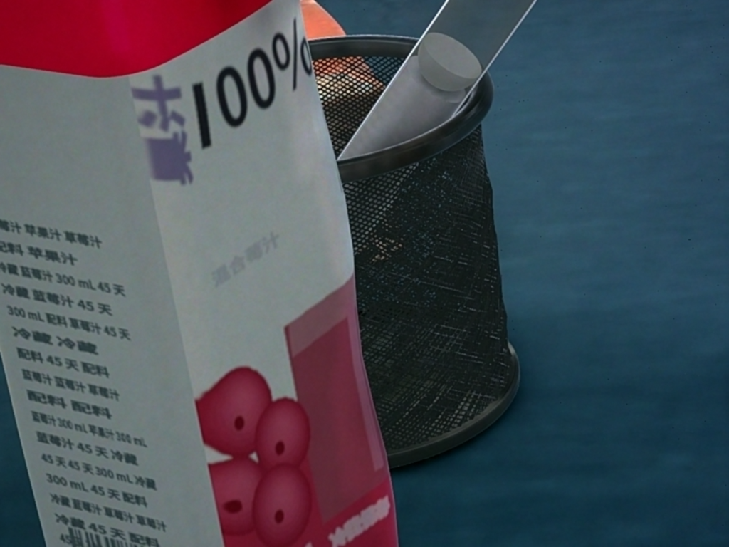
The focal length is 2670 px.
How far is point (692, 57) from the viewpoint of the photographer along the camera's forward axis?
35.47 inches

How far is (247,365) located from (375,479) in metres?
0.052

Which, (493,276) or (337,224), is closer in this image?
(337,224)

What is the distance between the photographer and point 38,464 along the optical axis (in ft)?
1.760

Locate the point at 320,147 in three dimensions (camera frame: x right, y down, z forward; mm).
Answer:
(-9, -24, 518)

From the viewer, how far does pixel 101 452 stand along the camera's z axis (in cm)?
52.3

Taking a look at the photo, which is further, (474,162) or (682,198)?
(682,198)

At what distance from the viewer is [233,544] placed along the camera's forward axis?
51.8 centimetres

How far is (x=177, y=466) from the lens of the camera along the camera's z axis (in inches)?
20.12

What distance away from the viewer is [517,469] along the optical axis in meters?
0.669

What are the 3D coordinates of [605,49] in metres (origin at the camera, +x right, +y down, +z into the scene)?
(0.083, -0.077, 0.918)

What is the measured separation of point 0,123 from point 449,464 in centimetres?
21.4

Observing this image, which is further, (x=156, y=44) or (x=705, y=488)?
(x=705, y=488)

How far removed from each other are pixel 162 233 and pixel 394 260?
172 millimetres

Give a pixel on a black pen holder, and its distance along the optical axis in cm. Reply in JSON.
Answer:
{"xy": [443, 353], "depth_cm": 67.2}

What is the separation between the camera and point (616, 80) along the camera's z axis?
89.1 cm

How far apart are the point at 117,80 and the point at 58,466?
94 mm

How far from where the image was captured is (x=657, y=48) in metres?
0.913
